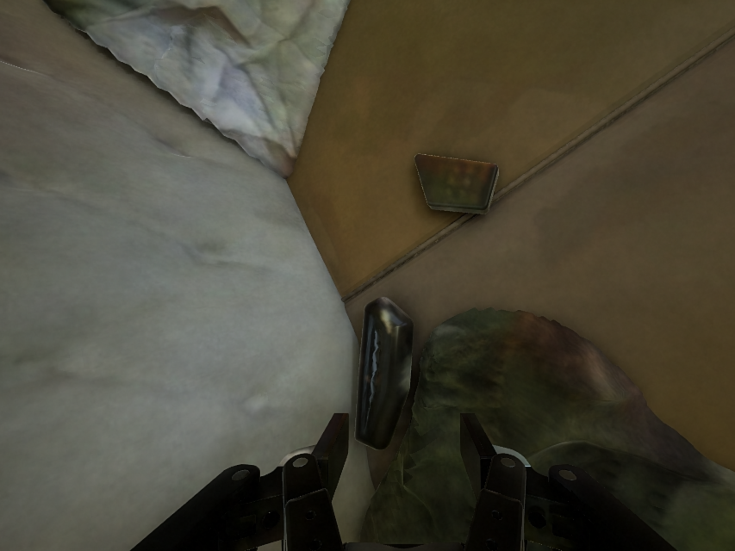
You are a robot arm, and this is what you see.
Which of the two, the dark elongated block at (379, 336) or the small dark flat block at (455, 176), is bigger when measured along its longest axis? Reply in plain English. -> Setting the dark elongated block at (379, 336) against the small dark flat block at (455, 176), the bigger one is the dark elongated block.
Could a parallel gripper set to 4.1 in close around the dark elongated block at (379, 336)? -> yep
What's the minimum gripper opening that fits around the small dark flat block at (455, 176)? Give it in inches. Reply in plain English. -> The true width of the small dark flat block at (455, 176) is 2.0 in.
Give me the depth of the dark elongated block at (379, 336). Give it in inches. Reply in plain English. -> The dark elongated block at (379, 336) has a depth from the camera of 9.6 in.
please estimate depth for the small dark flat block at (455, 176)
Give it in inches. Reply in plain English. -> The small dark flat block at (455, 176) appears at a camera distance of 10.3 in.
